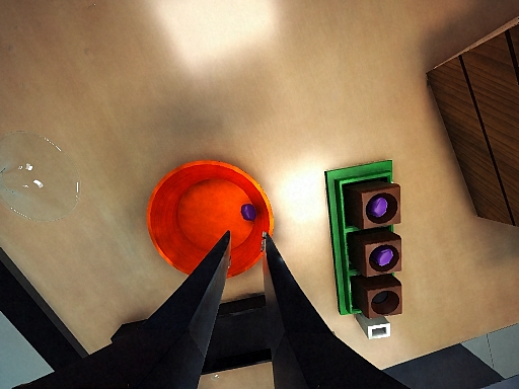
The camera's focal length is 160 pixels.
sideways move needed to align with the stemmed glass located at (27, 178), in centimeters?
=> I'd say 17.1 cm to the left.
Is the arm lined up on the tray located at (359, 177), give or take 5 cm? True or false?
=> false
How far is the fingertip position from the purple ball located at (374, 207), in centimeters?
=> Close to 9.3 cm.
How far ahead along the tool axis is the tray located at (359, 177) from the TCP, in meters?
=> About 0.040 m along the axis.
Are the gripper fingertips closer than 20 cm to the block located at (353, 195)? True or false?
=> true
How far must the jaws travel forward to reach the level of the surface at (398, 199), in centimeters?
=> 2.1 cm along the approach axis.
